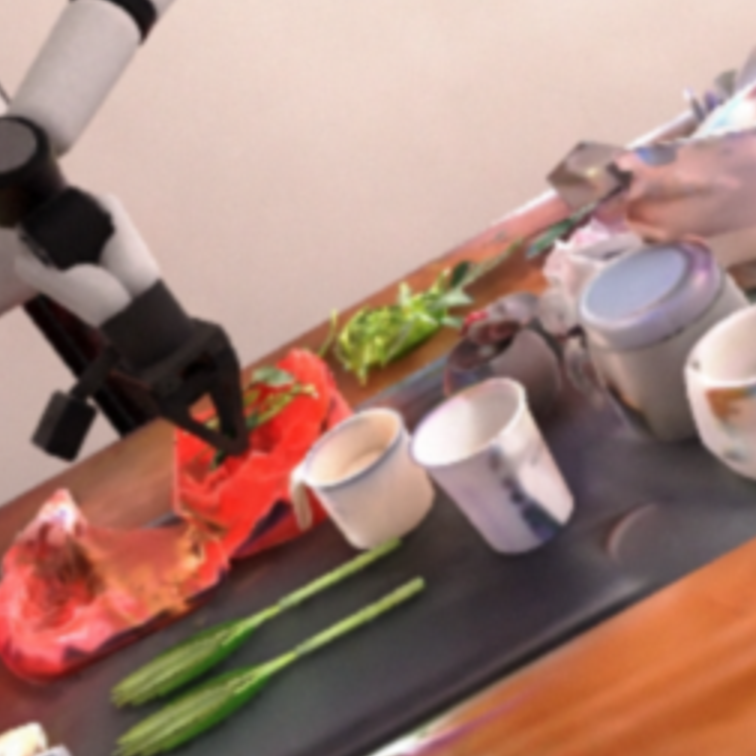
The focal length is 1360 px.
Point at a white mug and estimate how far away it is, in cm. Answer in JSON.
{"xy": [385, 490], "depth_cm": 89.3}
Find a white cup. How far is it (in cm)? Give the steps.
Location: (505, 499)
Opposite edges: (453, 396), (529, 548)
Apparent span = √((529 - 453)² + (548 - 396)²) = 170 px
Physical span ≈ 10.6 cm
Depth = focal length × physical span / apparent span = 1360 × 10.6 / 170 = 84.8 cm
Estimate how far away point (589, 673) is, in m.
0.707
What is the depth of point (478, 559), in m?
0.850
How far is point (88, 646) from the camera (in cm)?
97.7
